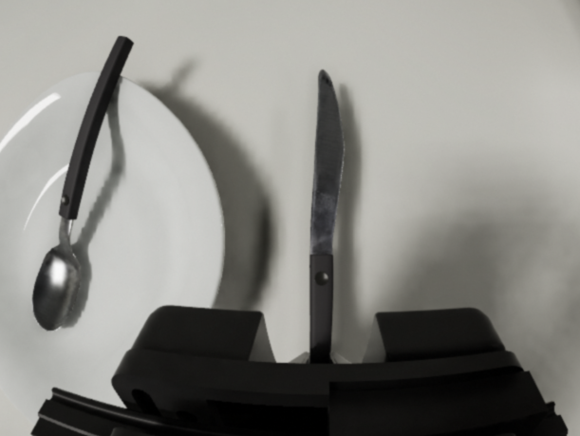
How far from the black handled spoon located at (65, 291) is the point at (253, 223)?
13.8cm
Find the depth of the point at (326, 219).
16.5cm
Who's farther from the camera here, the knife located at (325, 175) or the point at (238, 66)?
The point at (238, 66)
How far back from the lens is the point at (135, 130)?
18.1cm
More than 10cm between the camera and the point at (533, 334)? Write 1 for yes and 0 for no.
1
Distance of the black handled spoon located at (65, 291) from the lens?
18.8cm
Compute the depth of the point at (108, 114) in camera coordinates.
18.6cm
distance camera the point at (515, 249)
17.7cm
